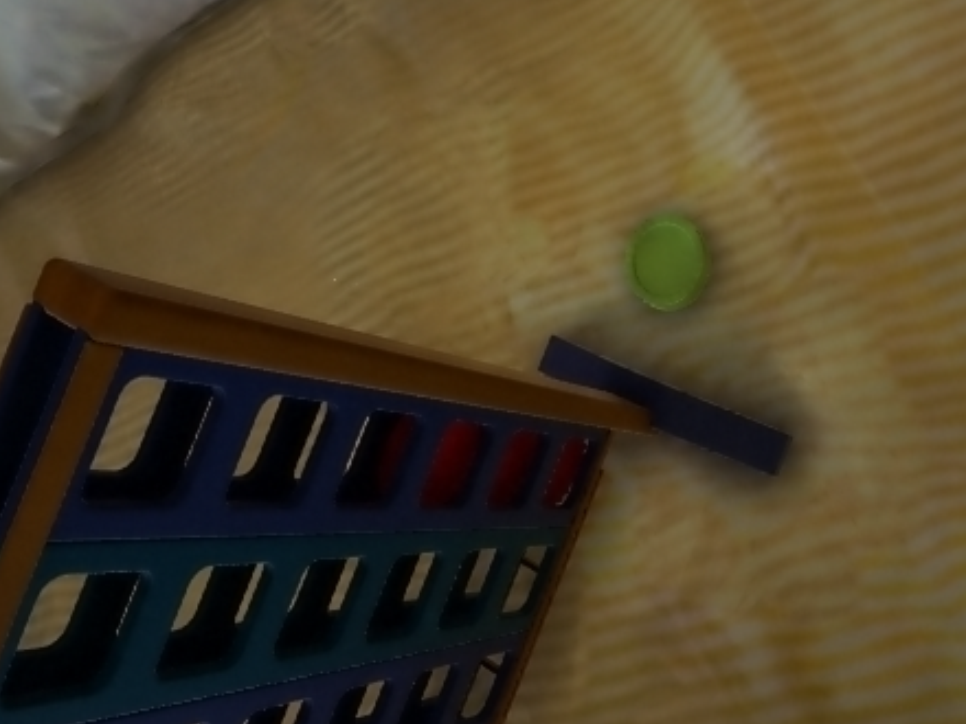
The width across the green disc located at <653, 262> works out to 3.1 cm.
The range from the camera to the green disc located at <653, 262> is 36.0 cm.
